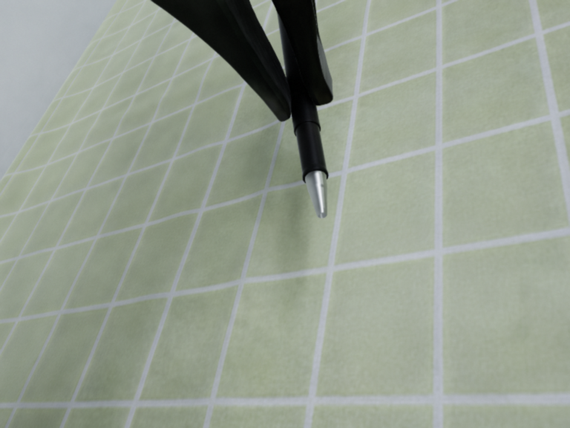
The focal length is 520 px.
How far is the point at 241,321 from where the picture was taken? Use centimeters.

19.3

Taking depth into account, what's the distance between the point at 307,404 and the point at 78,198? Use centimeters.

24.0

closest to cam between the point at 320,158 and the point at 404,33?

point at 320,158

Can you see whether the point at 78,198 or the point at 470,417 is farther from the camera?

point at 78,198

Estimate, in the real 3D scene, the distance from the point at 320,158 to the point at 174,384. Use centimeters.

10.1

